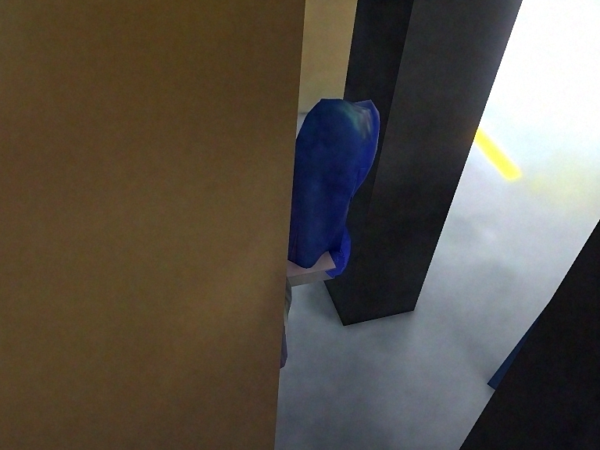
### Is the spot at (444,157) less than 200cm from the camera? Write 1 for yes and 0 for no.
1

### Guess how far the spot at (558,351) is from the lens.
47.5cm

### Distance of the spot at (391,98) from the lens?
69.3cm

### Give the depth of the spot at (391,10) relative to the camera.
65.7cm

